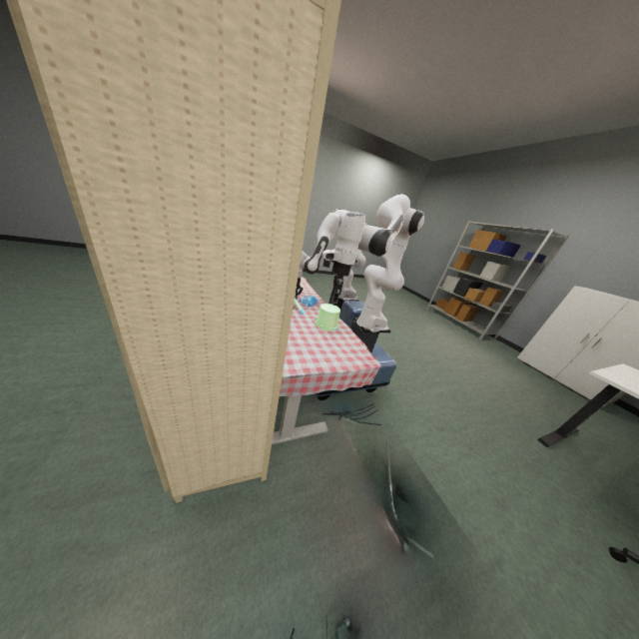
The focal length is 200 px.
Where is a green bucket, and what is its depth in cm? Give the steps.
Location: (323, 319)
Endpoints: (324, 329), (332, 304)
Apparent span = sqrt((332 - 324)^2 + (329 - 304)^2) = 26 px
True span ≈ 16.5 cm
Distance = focal length * true span / apparent span = 200 * 16.5 / 26 = 126.9 cm
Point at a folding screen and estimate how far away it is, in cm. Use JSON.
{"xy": [218, 108], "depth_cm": 38.7}
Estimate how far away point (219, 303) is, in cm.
56.7
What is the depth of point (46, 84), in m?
0.313
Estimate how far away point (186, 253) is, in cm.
48.2
